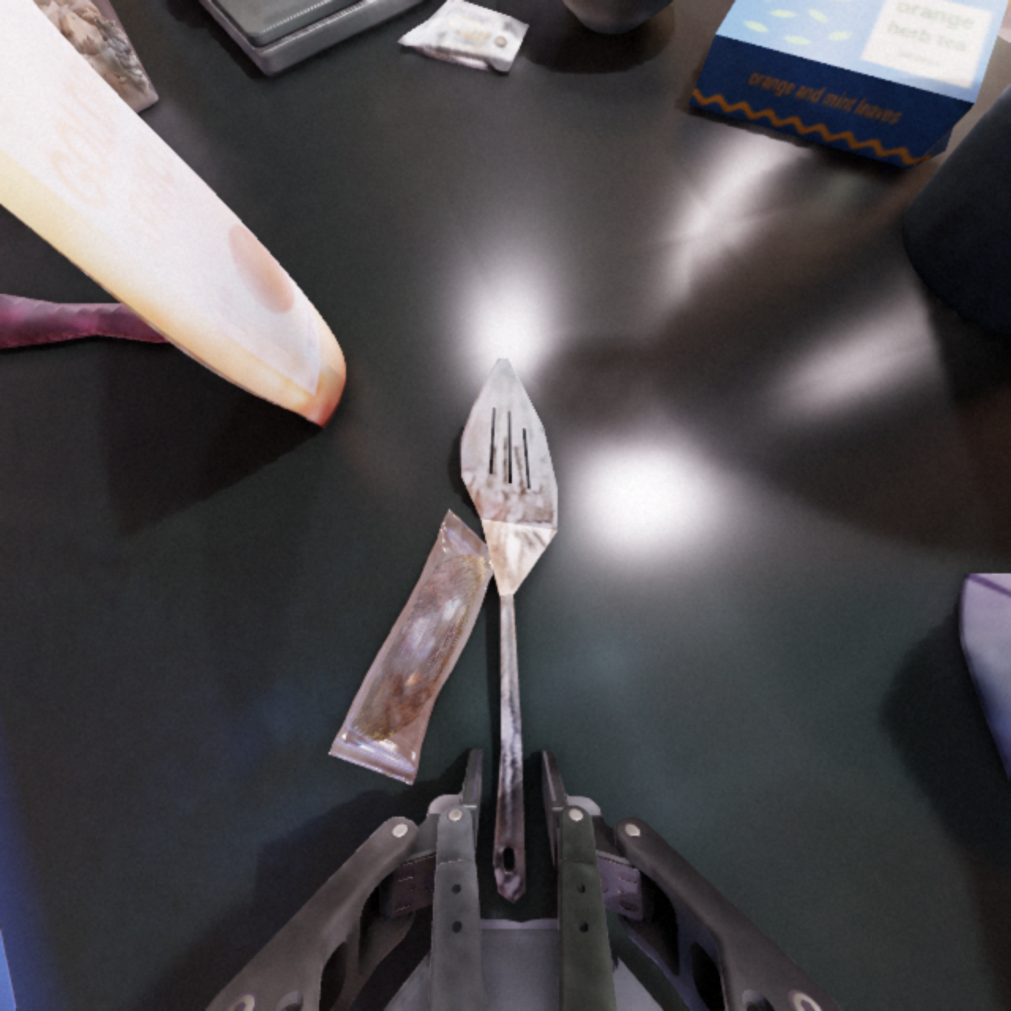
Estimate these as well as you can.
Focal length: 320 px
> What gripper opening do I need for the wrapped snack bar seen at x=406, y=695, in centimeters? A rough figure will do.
4 centimeters
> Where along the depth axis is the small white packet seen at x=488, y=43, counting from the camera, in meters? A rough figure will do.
0.29 meters
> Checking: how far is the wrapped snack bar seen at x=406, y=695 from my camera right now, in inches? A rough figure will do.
6 inches
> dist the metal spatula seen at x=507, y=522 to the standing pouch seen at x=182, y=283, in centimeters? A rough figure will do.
16 centimeters
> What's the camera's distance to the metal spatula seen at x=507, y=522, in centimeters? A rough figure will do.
19 centimeters
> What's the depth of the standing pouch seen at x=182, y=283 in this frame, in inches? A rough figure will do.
4 inches
